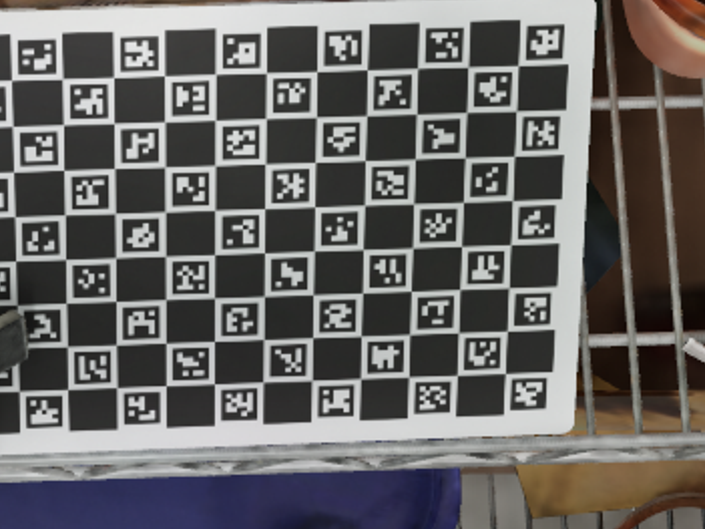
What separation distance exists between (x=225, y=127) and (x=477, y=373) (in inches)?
6.16

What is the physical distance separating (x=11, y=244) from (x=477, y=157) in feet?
0.621

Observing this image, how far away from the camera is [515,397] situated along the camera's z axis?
1.686 metres

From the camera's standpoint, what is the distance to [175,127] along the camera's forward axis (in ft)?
5.277

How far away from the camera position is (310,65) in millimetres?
1602

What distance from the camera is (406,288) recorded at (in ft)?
5.430

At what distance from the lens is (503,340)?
1.672 meters

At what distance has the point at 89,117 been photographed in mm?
1602

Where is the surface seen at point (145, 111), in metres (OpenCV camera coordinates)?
(-0.081, -0.060, 1.603)

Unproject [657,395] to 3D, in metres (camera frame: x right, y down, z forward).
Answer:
(0.157, 0.067, 2.104)

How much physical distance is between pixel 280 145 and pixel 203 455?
0.471 ft

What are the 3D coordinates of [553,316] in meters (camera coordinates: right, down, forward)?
(0.082, 0.021, 1.669)

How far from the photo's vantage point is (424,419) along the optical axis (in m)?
1.686

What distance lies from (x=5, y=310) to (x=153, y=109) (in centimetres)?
10.6

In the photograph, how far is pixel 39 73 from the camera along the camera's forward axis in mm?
1590

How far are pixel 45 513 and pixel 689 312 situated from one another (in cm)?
44.8

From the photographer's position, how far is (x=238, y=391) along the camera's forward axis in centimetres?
166.9
